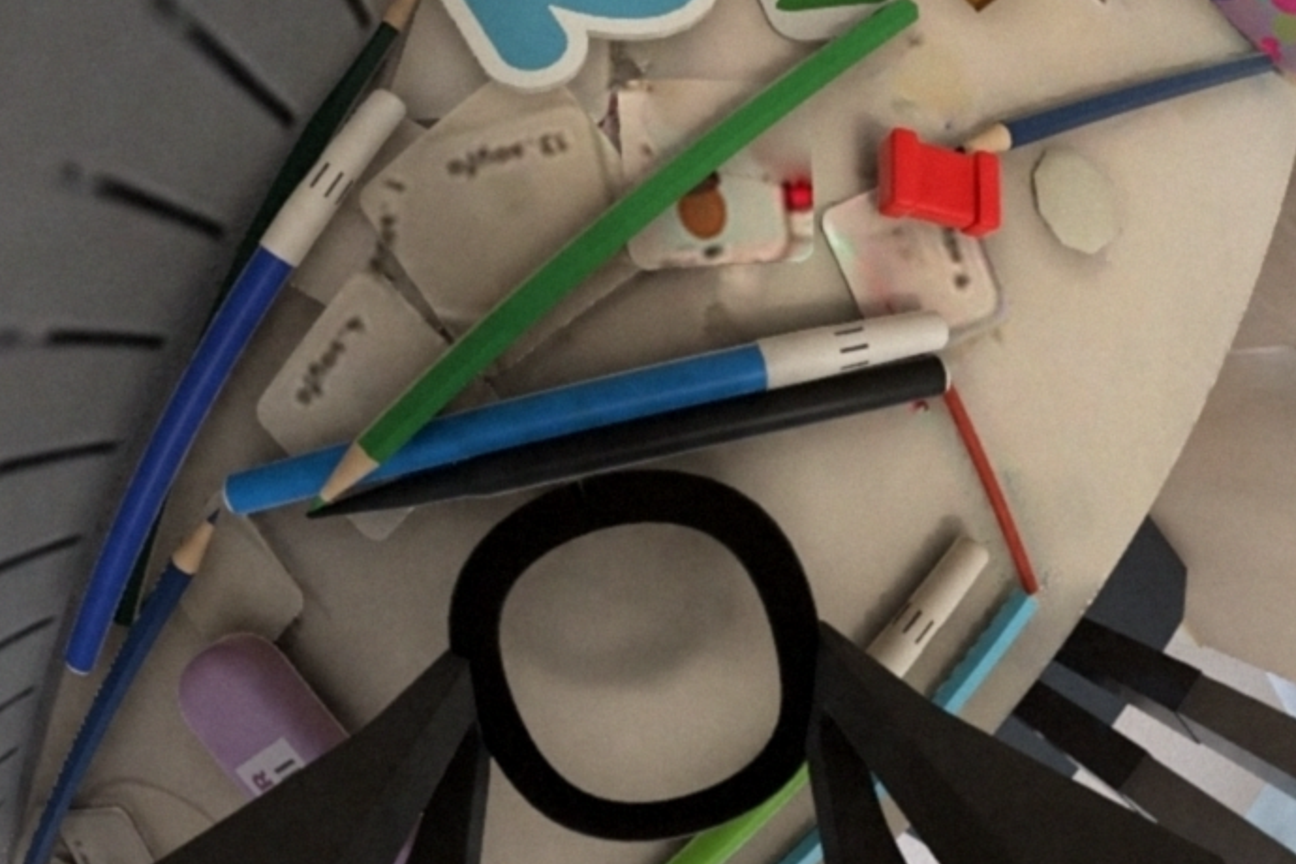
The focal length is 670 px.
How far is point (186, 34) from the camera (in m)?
0.072
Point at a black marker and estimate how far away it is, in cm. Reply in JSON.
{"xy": [675, 425], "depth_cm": 12.4}
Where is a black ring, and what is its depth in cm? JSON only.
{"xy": [763, 776], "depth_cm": 10.5}
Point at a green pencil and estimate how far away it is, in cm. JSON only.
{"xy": [487, 329], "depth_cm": 11.7}
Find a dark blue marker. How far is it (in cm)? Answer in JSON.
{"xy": [147, 485], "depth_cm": 12.1}
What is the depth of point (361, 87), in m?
0.124
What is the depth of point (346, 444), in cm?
12.5
